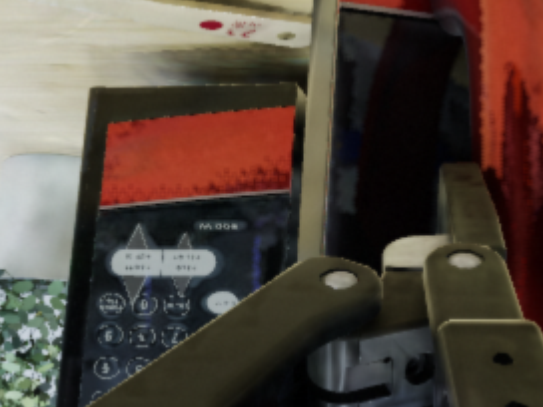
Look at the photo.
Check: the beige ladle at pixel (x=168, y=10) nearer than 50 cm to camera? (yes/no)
Yes.

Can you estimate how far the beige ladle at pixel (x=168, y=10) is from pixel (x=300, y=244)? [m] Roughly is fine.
0.19 m.

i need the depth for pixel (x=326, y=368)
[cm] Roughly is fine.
12 cm.

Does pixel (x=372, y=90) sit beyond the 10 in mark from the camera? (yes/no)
No.

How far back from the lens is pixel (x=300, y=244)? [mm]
209 mm.

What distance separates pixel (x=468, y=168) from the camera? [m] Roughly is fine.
0.16 m.

